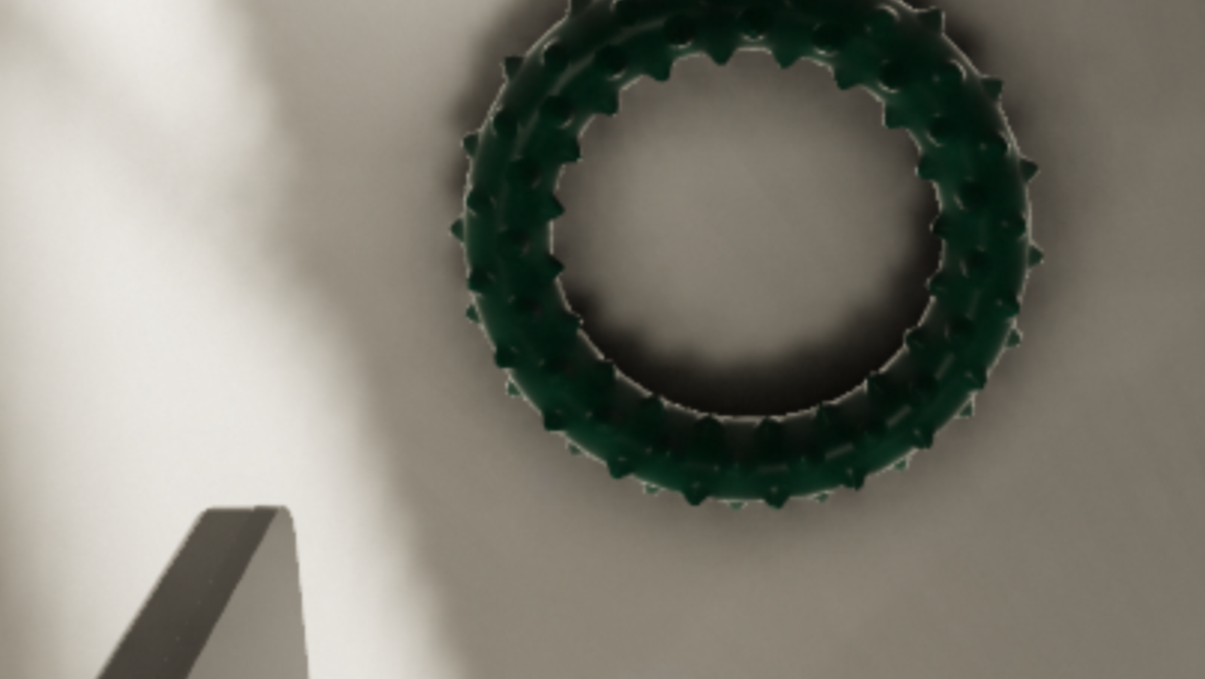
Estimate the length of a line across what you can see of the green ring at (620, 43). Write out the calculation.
Physical size: about 5.9 cm
Edges: (466, 262), (1028, 191)
Apparent size = sqrt((1028 - 466)^2 + (262 - 191)^2) = 566 px
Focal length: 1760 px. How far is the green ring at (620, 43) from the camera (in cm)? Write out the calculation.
Depth = focal length * physical size / apparent size = 1760 * 5.9 / 566 = 18.3 cm
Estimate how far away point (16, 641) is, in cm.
21.4
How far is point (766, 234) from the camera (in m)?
0.195
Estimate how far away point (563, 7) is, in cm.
18.6
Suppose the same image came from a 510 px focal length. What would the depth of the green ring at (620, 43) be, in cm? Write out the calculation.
Depth = focal length * physical size / apparent size = 510 * 5.9 / 566 = 5.3 cm
